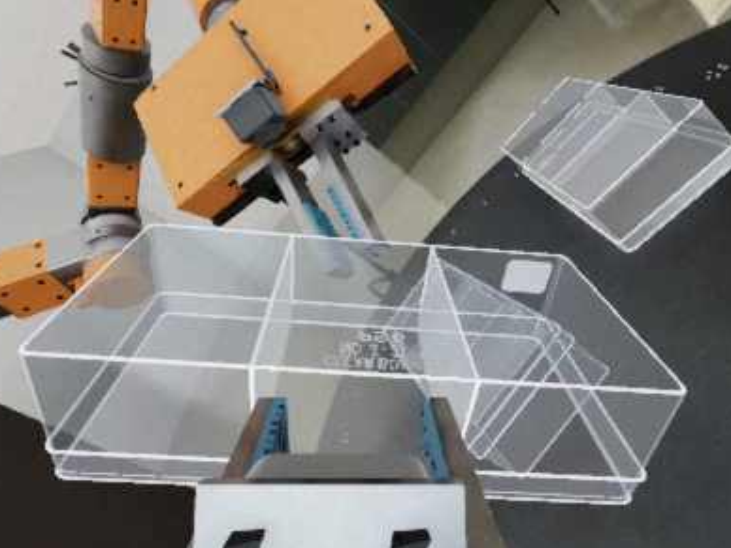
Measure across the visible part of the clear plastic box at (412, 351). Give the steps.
Real size ≈ 20.6 cm
Edge pixels: (32, 333), (664, 364)
Size in pixels = √((664 − 32)² + (364 − 333)²) = 633 px
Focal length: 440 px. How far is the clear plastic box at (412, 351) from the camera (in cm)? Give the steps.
Depth = focal length × real size / size in pixels = 440 × 20.6 / 633 = 14.3 cm
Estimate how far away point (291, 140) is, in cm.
24.4
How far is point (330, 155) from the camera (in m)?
0.23
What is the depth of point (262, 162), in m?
0.24
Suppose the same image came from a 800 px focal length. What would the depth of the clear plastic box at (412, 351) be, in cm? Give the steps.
Depth = focal length × real size / size in pixels = 800 × 20.6 / 633 = 26.0 cm
